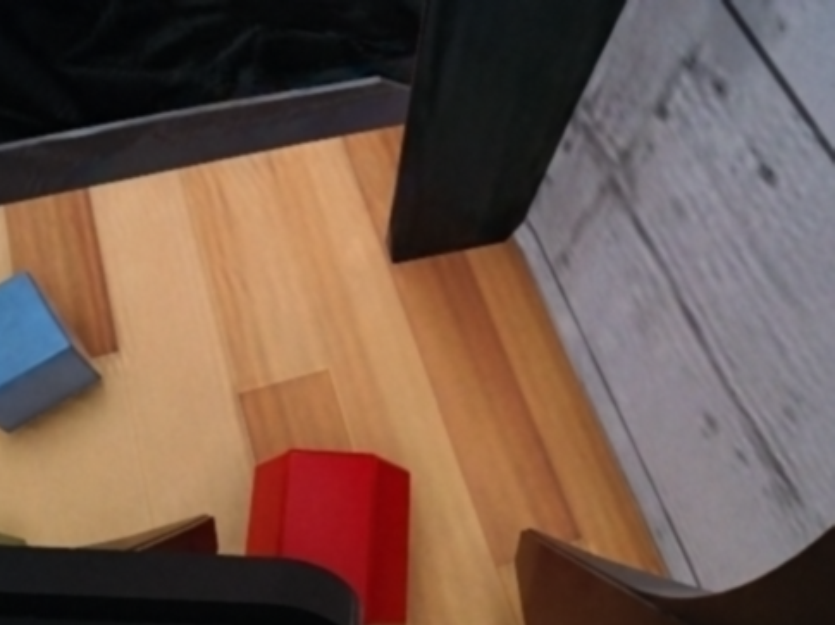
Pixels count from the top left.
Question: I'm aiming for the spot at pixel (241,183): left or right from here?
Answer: Hmm, left.

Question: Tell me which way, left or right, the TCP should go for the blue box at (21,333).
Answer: It's left for the blue box at (21,333).

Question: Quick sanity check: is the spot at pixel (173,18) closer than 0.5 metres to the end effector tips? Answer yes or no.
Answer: yes

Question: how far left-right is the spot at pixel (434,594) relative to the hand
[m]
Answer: That's 0.017 metres to the right.

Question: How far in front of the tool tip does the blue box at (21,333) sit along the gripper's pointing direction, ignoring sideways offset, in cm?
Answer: About 4.7 centimetres.

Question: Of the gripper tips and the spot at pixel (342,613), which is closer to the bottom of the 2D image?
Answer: The spot at pixel (342,613) is closer to the bottom edge than the gripper tips.

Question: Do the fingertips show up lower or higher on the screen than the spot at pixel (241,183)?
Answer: The fingertips are lower in the image.

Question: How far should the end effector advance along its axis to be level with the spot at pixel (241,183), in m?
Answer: Looks like 0.126 metres.

